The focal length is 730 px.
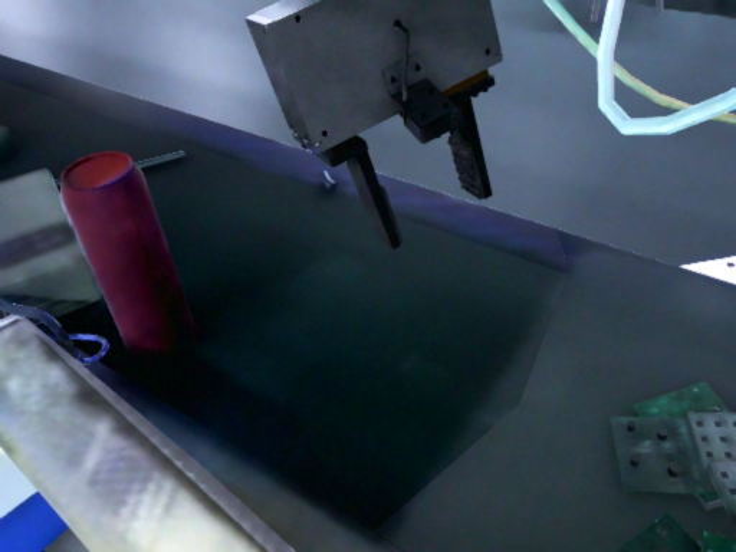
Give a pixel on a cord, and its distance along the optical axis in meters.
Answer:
(9, 308), 0.248 meters

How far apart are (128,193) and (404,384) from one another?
0.235 meters

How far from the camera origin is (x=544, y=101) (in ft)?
7.778

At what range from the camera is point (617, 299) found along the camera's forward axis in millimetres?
577

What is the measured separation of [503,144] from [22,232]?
5.726ft

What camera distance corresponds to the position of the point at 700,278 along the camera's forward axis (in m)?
0.588

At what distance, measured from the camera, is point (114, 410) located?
0.259 metres

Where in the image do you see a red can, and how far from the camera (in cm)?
[134,293], 53.0 cm

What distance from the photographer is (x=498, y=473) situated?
1.528 ft

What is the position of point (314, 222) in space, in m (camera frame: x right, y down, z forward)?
(-0.052, -0.052, 0.700)

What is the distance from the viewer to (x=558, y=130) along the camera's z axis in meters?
2.223

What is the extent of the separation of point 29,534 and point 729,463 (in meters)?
0.410

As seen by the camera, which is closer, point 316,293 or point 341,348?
point 341,348

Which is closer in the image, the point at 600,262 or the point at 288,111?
the point at 288,111

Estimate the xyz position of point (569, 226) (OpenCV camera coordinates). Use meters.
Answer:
(0.515, -0.127, 1.853)

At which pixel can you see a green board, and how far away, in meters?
(667,406), 0.483 meters

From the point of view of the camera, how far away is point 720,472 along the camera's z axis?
418 millimetres

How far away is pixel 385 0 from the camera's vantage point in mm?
429

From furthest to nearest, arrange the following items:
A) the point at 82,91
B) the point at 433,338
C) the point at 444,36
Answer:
the point at 82,91, the point at 433,338, the point at 444,36

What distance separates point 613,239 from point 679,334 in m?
1.315
